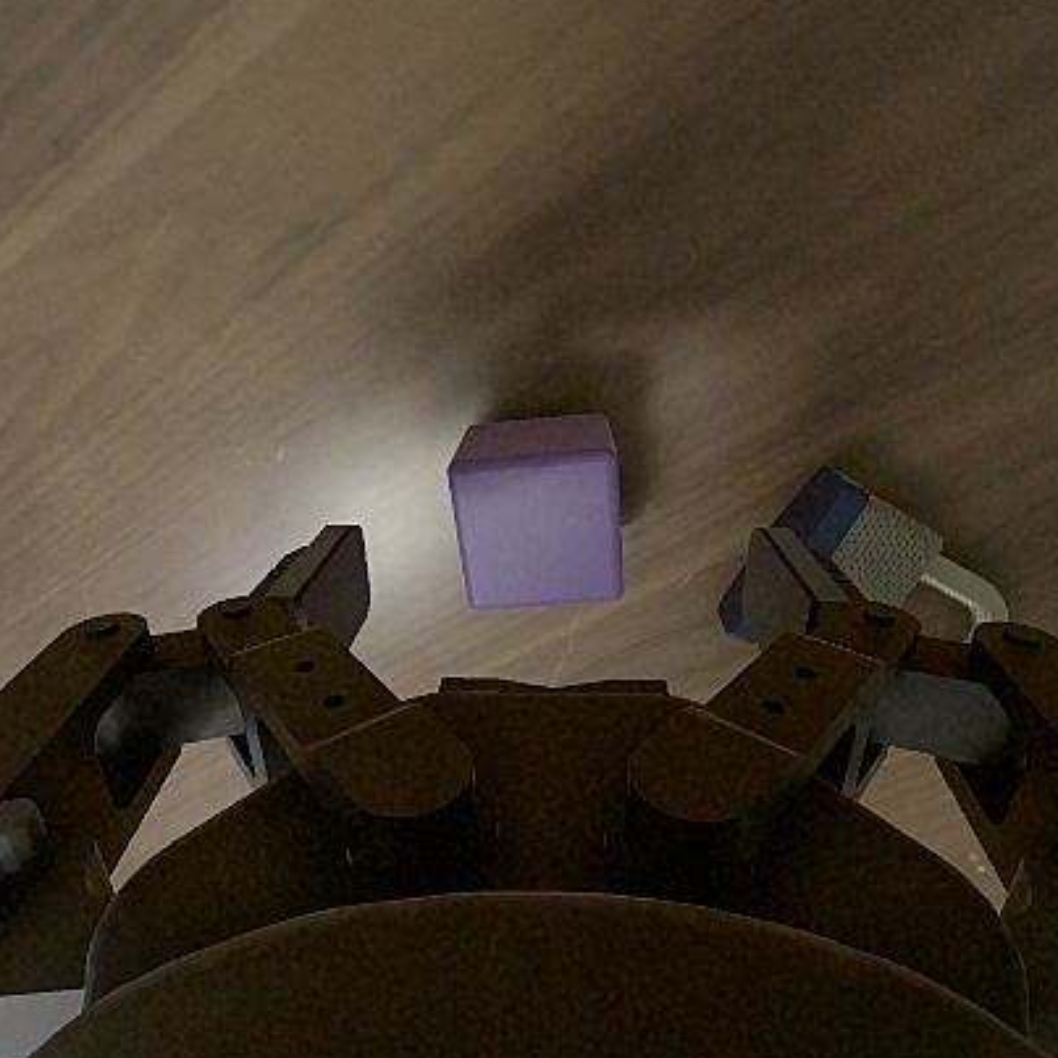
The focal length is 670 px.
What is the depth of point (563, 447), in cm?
16.4
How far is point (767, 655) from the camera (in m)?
0.086
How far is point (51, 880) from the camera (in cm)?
7.0
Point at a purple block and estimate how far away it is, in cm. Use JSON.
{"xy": [510, 513], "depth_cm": 16.5}
